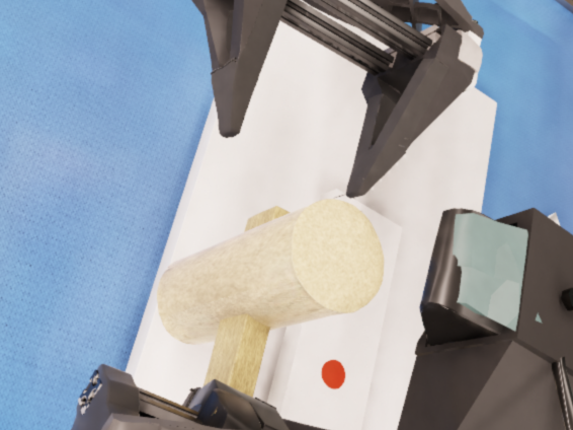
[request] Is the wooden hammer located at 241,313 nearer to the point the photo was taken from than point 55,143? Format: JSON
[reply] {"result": true}
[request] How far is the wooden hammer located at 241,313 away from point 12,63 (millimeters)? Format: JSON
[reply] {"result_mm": 206}
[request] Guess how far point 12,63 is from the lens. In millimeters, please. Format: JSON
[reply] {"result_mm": 437}
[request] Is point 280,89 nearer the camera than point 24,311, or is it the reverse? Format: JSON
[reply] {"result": "point 24,311"}
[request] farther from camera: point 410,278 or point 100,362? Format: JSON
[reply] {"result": "point 410,278"}
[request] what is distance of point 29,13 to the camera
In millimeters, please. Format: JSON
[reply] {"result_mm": 449}
